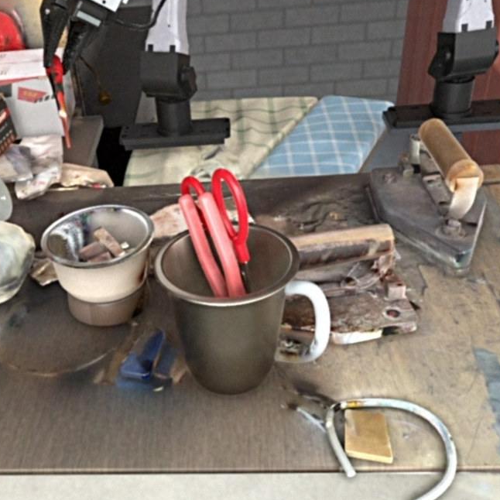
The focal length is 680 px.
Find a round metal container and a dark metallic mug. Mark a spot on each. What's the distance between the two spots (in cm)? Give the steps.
Round metal container: at (106, 303), depth: about 82.8 cm
Dark metallic mug: at (233, 361), depth: about 68.5 cm
Offset across the image: about 15.3 cm
Depth offset = 82.8 - 68.5 = 14.3 cm
Distance = sqrt(offset across the image^2 + depth offset^2) = sqrt(15.3^2 + 14.3^2) = 20.9 cm
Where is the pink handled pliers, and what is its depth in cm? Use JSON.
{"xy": [235, 279], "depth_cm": 68.7}
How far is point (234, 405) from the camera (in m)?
0.723
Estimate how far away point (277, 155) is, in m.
1.305
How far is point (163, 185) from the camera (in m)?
1.115
